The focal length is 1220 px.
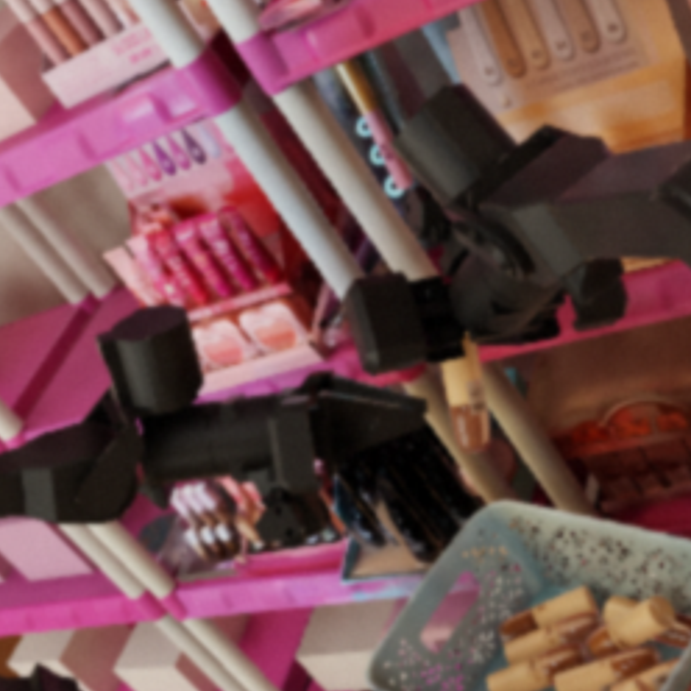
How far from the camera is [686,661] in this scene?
2.791 ft

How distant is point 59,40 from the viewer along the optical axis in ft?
3.569

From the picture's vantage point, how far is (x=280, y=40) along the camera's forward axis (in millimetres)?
936

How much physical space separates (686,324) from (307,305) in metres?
0.369

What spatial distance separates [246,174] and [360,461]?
355 millimetres

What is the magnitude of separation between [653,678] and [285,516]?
1.081 ft

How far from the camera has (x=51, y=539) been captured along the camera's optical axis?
170.2 cm

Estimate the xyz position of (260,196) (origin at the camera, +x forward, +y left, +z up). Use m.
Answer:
(1.243, 0.087, 0.151)

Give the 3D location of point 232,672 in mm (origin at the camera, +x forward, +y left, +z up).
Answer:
(1664, 156, -451)

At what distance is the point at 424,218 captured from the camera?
787 mm

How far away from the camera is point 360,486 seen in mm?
1305

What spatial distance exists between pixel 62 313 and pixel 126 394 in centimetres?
82.7

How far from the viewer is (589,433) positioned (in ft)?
3.822

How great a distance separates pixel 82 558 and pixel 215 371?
0.609 meters

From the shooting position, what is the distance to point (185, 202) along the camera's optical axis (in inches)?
50.54

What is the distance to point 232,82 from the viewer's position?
3.271 feet

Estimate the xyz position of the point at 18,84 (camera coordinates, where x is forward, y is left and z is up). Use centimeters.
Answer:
(113.5, 30.4, 24.1)
